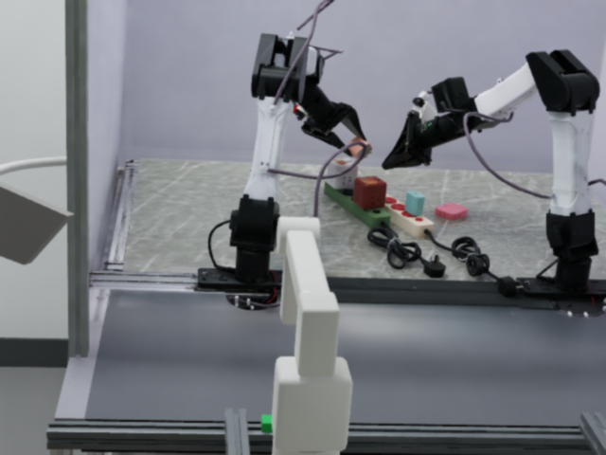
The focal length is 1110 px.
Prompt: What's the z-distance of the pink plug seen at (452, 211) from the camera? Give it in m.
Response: 2.47 meters

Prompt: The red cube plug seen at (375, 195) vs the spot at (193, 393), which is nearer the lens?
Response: the spot at (193, 393)

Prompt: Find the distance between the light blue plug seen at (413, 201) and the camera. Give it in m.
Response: 2.38 meters

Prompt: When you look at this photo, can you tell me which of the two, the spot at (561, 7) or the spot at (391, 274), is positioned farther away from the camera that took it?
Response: the spot at (561, 7)

